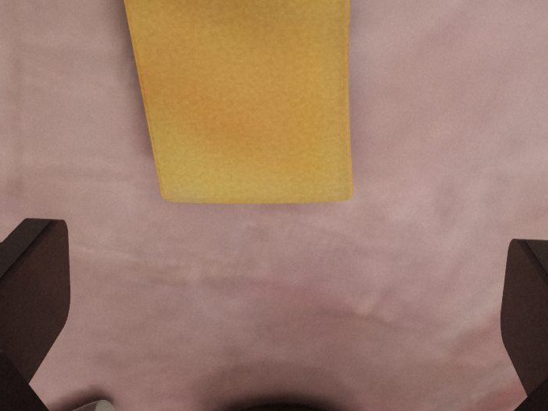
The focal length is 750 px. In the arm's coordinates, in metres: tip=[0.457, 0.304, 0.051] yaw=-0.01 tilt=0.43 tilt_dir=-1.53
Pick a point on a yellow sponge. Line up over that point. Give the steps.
Yellow sponge: at (264, 116)
Going straight down, the gripper lands at: (293, 16)
Gap right in the image ≈ -0.009 m
Gap up in the image ≈ -0.039 m
Image right, in the arm's axes = (cos(yaw), sin(yaw)) = (cos(-0.01), sin(-0.01)) = (1.000, -0.010)
Image up, in the arm's axes = (-sin(yaw), cos(yaw)) = (0.010, 1.000)
Move = gap right * image right + gap up * image up = -0.009 * (1.000, -0.010) + (-0.039) * (0.010, 1.000) = (-0.009, -0.039) m
Target = tip + move = (0.457, 0.304) + (-0.009, -0.039) = (0.448, 0.265) m
Distance to move = sqrt((-0.009)^2 + (-0.039)^2) = 0.040 m
Lined up before moving (within 0.02 m)? 0.040 >= 0.02, so no
